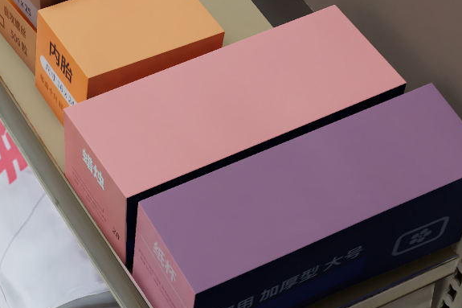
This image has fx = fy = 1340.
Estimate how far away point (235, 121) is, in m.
1.09
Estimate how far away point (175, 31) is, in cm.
115.2
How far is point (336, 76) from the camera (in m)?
1.13
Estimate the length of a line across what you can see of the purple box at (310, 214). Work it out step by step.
Actual size ~ 13.8 cm
Edges: (279, 144), (344, 289)
Apparent size = sqrt((344 - 279)**2 + (289 - 144)**2) = 159 px
